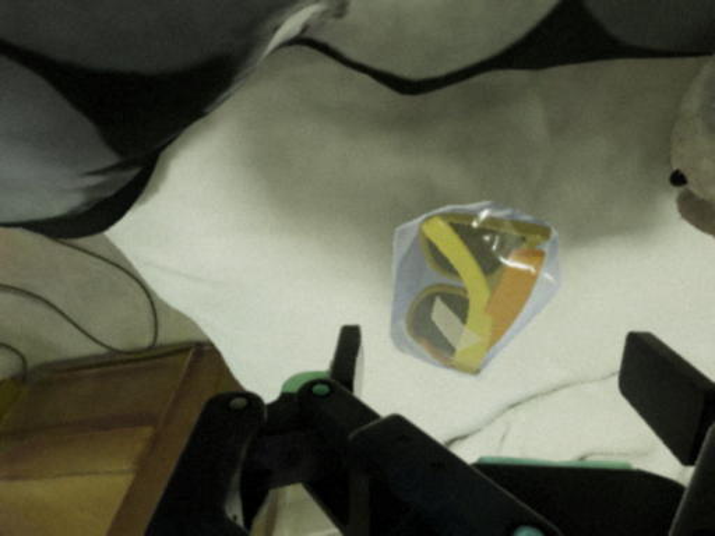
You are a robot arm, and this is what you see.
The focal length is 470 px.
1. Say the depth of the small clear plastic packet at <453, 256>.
approx. 17.1 cm
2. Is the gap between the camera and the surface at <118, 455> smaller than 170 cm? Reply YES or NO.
YES
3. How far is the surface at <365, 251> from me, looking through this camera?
approx. 25.9 cm
